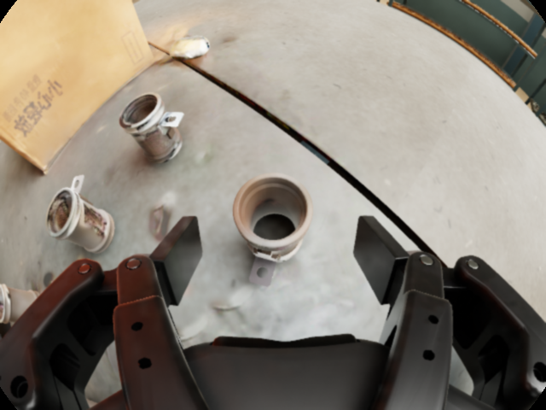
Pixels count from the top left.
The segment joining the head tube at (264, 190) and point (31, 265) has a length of 0.42 meters.
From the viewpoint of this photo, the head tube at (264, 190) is 0.18 meters away.
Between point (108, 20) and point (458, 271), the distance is 0.52 meters.
